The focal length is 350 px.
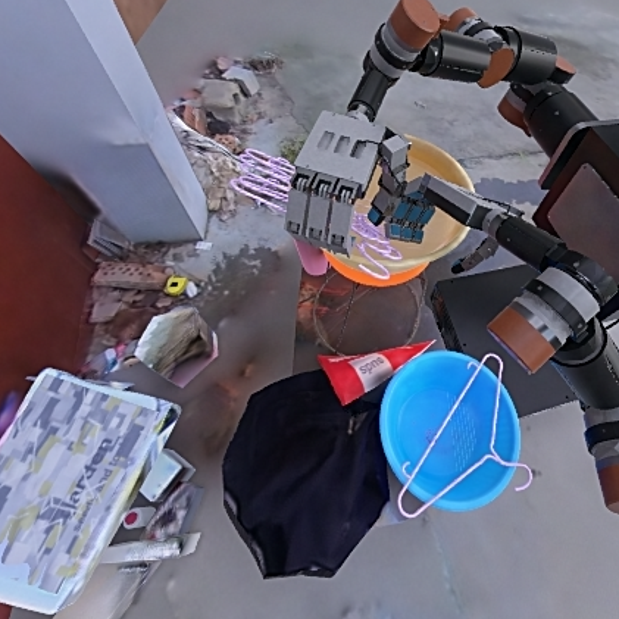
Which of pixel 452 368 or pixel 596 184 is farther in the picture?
pixel 452 368

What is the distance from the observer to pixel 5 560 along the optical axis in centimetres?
108.4

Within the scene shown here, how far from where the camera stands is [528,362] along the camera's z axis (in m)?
0.330

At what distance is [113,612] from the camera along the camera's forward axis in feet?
4.125

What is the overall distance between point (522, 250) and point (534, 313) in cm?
9.9

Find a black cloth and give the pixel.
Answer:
(325, 471)

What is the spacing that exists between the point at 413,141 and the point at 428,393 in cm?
72.9

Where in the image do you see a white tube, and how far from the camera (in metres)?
(160,546), 1.266 metres

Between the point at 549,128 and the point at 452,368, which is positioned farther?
the point at 452,368

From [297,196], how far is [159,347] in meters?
1.033

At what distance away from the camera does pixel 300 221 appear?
0.483 meters

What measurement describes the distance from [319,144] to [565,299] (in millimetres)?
373

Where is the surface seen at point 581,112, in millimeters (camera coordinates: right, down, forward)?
(610, -440, 597)

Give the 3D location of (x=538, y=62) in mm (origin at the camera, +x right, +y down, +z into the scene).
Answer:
(505, -547, 592)

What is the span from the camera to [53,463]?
3.759 ft

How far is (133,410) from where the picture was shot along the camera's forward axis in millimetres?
1168

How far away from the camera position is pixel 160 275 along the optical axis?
5.635 ft

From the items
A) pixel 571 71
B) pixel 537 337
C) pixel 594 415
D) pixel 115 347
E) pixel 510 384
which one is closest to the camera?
pixel 537 337

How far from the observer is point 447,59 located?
48.2 cm
